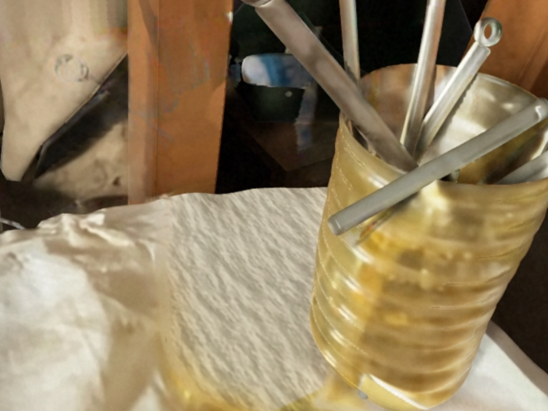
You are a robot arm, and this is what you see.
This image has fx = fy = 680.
Work out which of the metal rod located at (343, 92) and the small spanner located at (461, 80) is closer to the camera.
Answer:
Of the metal rod located at (343, 92) and the small spanner located at (461, 80), the shallower in depth is the metal rod.
Work out which of the spot at (6, 190) and the spot at (29, 136) is closer to the camera.
Answer:
Of the spot at (6, 190) and the spot at (29, 136), the shallower in depth is the spot at (29, 136).
Work out which of the spot at (458, 268) and the spot at (411, 82) is closer to the camera.
Answer:
Of the spot at (458, 268) and the spot at (411, 82), the shallower in depth is the spot at (458, 268).
Work out which of the spot at (348, 184) and the spot at (71, 78) is closer to the camera.
Answer:
Of the spot at (348, 184) and the spot at (71, 78), the shallower in depth is the spot at (348, 184).
